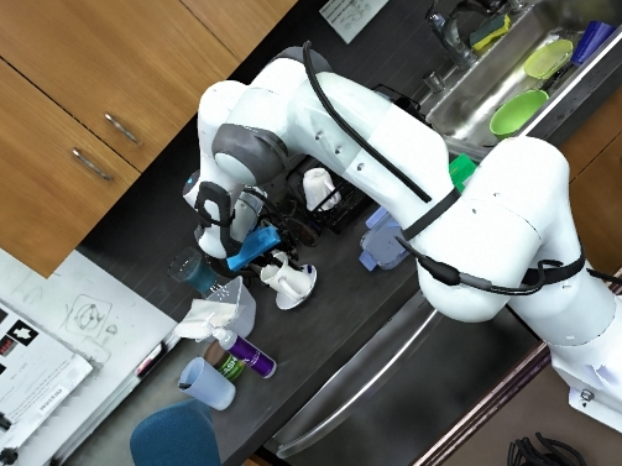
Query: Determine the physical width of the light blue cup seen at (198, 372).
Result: The breadth of the light blue cup seen at (198, 372) is about 0.08 m.
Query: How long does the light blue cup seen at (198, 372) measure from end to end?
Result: In the real world, the longest dimension of the light blue cup seen at (198, 372) is about 0.14 m.
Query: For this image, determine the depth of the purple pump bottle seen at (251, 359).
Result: The image puts the purple pump bottle seen at (251, 359) at a depth of 1.23 m.
